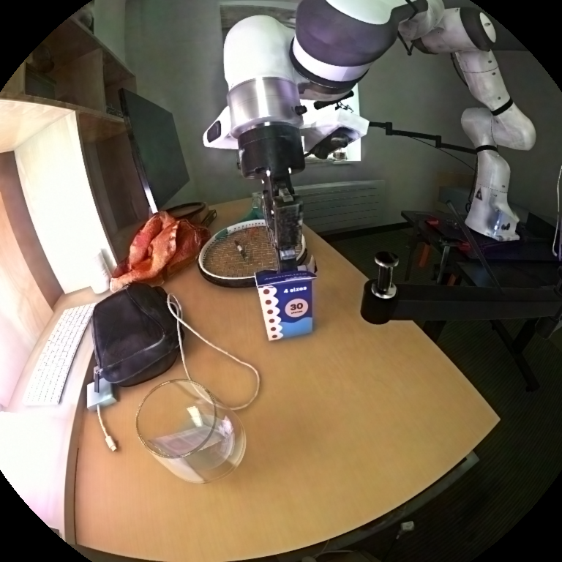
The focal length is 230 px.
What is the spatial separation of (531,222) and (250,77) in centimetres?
128.7

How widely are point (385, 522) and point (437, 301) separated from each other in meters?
0.976

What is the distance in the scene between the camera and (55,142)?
0.967 feet

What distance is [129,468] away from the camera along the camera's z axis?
0.568 ft

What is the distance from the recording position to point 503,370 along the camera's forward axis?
85.6 cm

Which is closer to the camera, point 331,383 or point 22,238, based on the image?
point 331,383

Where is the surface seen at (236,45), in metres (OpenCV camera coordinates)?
(-0.051, -0.270, 0.167)

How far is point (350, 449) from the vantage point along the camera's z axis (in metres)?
0.198

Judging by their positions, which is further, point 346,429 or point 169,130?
point 169,130

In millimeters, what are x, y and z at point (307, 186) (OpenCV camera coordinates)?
(233, -826, 1912)

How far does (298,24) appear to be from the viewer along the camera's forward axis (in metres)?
0.120

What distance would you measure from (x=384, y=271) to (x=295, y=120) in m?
0.189

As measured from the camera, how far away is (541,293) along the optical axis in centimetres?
12.4

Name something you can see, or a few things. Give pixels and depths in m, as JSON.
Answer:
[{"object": "blue plaster box", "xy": [278, 302], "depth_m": 0.307}, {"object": "black zippered pouch", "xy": [135, 342], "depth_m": 0.286}, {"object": "black monitor", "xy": [154, 173], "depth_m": 0.487}, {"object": "drinking glass", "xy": [175, 416], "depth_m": 0.218}, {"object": "white keyboard", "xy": [70, 323], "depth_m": 0.364}, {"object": "white jar", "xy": [89, 265], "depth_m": 0.424}]

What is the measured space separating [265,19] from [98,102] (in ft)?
2.052

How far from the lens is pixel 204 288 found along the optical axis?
0.480 meters

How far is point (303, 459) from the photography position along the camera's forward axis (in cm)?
19.5

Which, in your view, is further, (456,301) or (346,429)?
(346,429)
